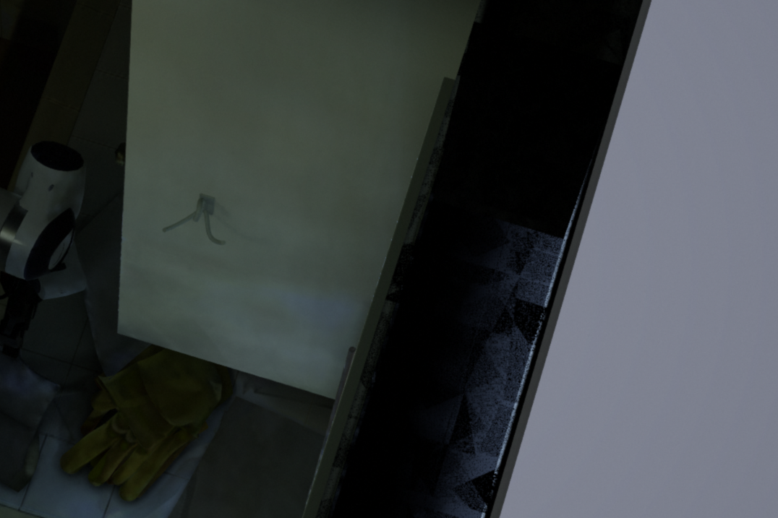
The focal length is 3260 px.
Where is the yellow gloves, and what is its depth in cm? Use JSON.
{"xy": [160, 402], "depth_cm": 435.5}
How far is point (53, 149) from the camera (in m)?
4.113
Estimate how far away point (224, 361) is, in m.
4.060
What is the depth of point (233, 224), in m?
3.679
